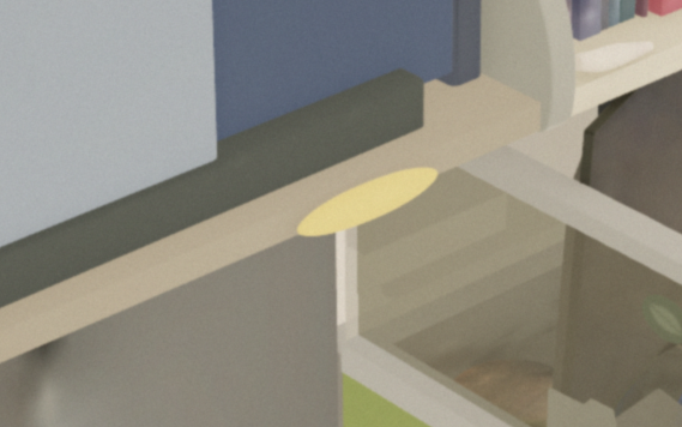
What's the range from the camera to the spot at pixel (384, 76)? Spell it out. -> eight feet
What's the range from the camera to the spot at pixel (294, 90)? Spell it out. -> eight feet
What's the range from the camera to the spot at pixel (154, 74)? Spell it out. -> seven feet
